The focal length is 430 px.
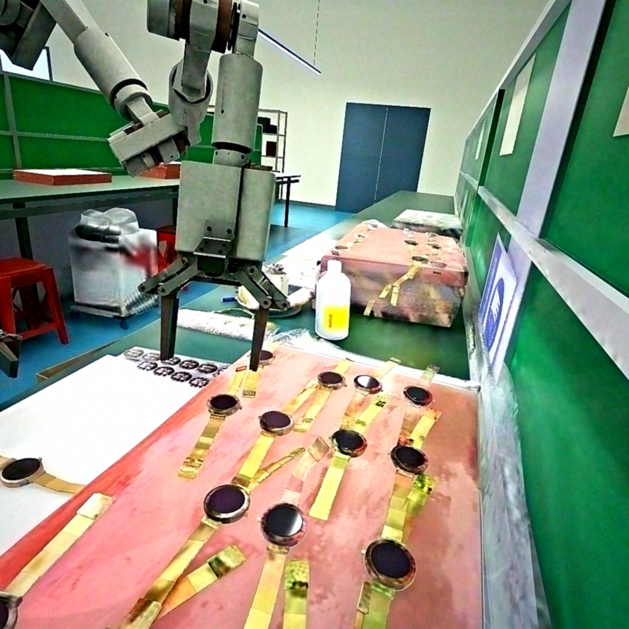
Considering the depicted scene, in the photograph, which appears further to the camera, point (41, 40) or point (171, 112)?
point (41, 40)

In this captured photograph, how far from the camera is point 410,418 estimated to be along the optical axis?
51.5cm

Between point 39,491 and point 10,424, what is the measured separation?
0.142m

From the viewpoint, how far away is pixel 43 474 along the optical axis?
0.460 meters

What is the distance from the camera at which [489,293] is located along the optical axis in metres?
0.854

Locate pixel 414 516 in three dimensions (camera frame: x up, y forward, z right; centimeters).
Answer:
(-17.7, 37.5, 8.7)

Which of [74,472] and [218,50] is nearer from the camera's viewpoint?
[218,50]

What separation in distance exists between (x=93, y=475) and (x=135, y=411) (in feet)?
0.404

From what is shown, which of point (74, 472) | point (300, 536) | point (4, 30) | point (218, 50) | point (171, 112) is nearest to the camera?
point (300, 536)

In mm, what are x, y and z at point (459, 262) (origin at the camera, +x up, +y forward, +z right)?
(126, 1041, 353)

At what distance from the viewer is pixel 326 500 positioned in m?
0.383

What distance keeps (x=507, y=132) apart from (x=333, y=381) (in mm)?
1007

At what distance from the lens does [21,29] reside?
769mm

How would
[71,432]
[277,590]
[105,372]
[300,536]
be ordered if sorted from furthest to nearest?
[105,372] → [71,432] → [300,536] → [277,590]

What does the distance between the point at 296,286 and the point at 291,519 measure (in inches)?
34.63

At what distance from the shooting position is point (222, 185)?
389mm

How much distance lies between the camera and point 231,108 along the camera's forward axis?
38.4 centimetres

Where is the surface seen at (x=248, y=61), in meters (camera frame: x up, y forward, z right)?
(0.226, 0.382, -0.059)

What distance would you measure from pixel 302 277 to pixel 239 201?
898mm

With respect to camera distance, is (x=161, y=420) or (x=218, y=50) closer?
(x=218, y=50)

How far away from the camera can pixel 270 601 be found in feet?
0.964

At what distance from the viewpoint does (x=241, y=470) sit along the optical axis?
0.408 metres

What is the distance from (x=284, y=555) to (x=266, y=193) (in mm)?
303
